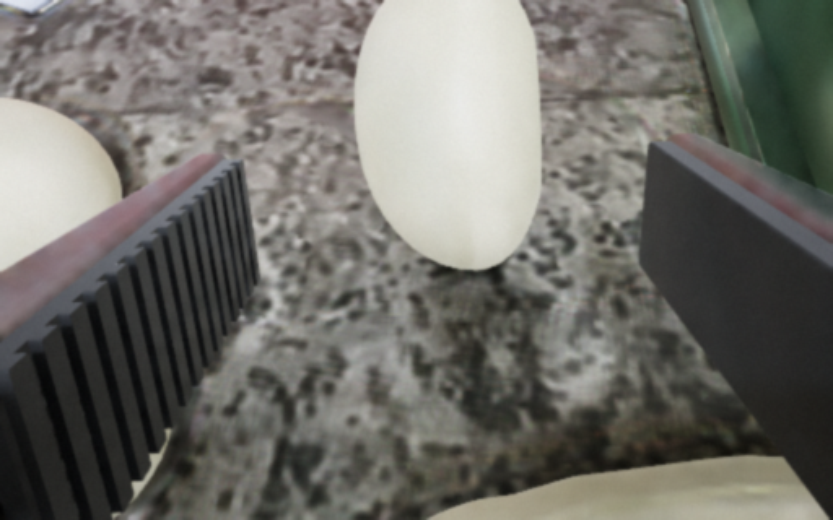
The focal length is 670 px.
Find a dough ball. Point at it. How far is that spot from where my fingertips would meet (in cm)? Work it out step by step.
Where the fingertips would meet: pixel (445, 200), depth ≈ 11.2 cm
Dough ball: pixel (438, 103), depth ≈ 12.0 cm
Ahead = object depth - fingertip depth = 12.0 - 11.2 = 0.8 cm
Right of the fingertips ≈ -0.1 cm
Down from the fingertips ≈ -1.8 cm
Total distance = √(ahead² + right² + down²) = √(0.8² + (-0.1)² + (-1.8)²) = 2.0 cm
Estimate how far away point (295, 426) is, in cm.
14.4
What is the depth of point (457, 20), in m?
0.121
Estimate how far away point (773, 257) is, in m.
0.064
